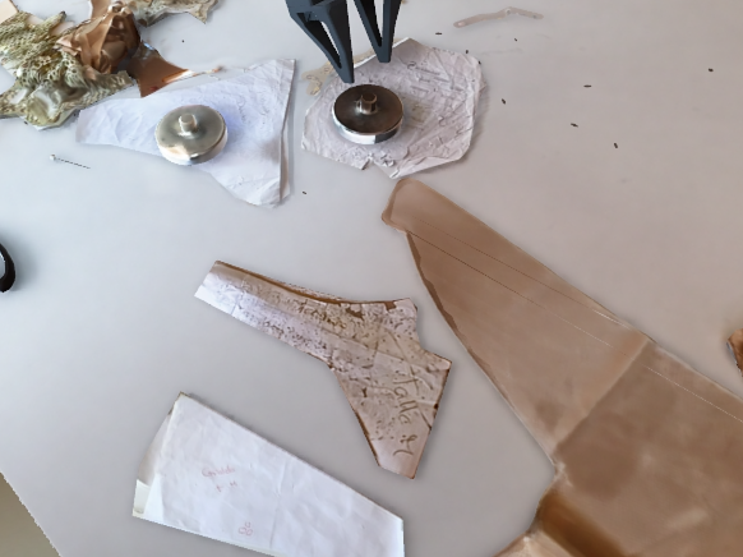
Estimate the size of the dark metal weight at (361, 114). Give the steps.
Real span: about 6.8 cm
Edges: (332, 114), (403, 114)
Apparent span = 403 - 332 = 71 px
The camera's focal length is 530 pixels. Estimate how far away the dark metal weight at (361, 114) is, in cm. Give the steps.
Distance from the camera = focal length * real span / apparent span = 530 * 6.8 / 71 = 50.8 cm
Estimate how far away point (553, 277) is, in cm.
43.7
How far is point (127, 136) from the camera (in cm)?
53.2
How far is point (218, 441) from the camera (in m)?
0.387
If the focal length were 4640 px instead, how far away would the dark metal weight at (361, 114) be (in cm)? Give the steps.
Distance from the camera = focal length * real span / apparent span = 4640 * 6.8 / 71 = 444.4 cm
